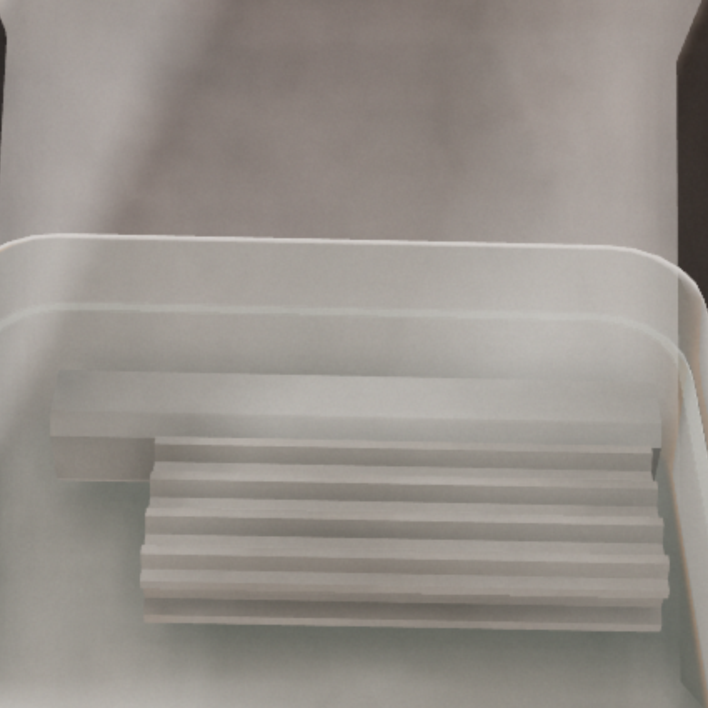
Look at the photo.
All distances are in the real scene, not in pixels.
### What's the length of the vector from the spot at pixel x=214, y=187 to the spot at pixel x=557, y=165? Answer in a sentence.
The spot at pixel x=214, y=187 and the spot at pixel x=557, y=165 are 3.1 cm apart.

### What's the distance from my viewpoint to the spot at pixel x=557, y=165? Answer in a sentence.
By my estimate, the spot at pixel x=557, y=165 is 16.0 cm from the camera.

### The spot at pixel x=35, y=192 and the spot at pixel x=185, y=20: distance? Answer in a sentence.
The spot at pixel x=35, y=192 and the spot at pixel x=185, y=20 sit about 2.5 cm from each other.

